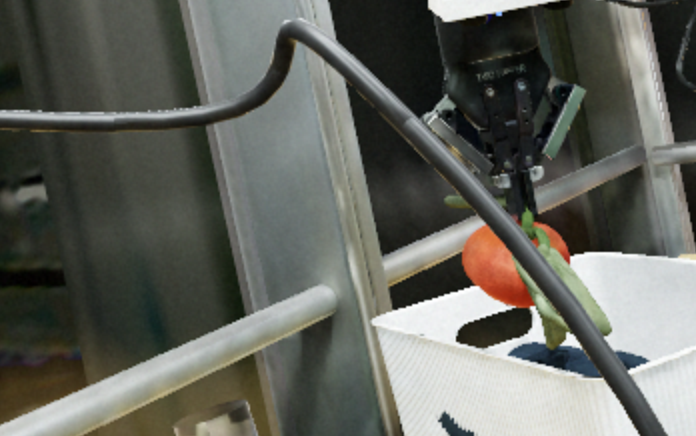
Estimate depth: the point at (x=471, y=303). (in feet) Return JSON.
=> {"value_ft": 3.9}
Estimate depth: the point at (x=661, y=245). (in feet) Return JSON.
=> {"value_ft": 6.7}
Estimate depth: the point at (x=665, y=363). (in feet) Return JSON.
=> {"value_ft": 2.7}
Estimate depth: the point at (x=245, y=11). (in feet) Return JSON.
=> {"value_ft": 4.1}
